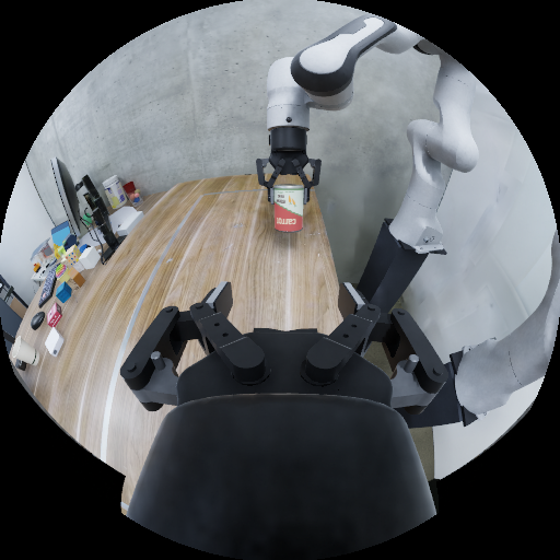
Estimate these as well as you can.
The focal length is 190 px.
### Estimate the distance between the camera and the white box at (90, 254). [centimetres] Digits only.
50.7

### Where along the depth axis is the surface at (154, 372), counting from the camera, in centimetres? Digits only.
6.6

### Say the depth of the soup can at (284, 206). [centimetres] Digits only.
38.5

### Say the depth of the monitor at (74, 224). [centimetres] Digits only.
47.0

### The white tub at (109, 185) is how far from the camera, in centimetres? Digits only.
75.9

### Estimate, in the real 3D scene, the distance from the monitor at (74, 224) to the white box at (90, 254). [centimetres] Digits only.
18.3

